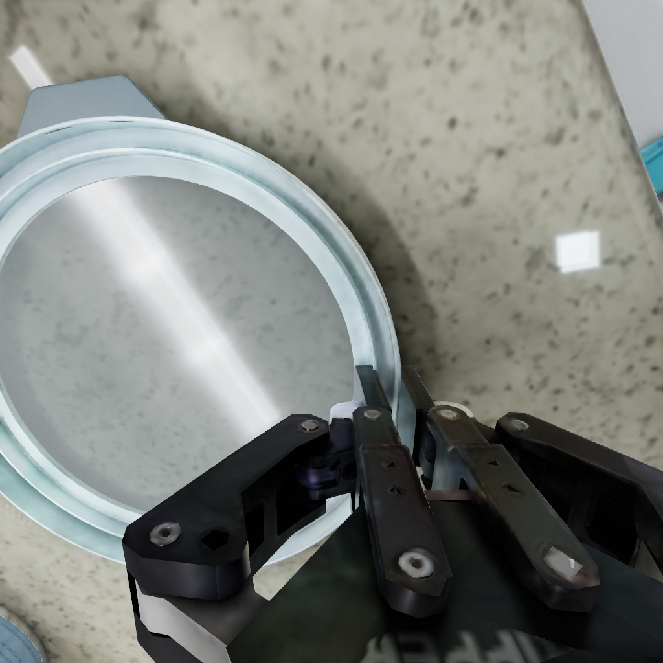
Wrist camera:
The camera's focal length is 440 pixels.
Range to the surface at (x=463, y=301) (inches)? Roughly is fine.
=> About 7 in.
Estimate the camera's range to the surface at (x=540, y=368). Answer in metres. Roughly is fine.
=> About 0.17 m.
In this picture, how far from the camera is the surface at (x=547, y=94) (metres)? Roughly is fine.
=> About 0.14 m.
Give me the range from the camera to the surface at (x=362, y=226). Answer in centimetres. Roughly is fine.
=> About 16 cm.
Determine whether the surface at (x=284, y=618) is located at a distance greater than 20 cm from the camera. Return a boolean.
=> False
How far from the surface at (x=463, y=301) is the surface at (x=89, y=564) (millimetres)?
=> About 231 mm.
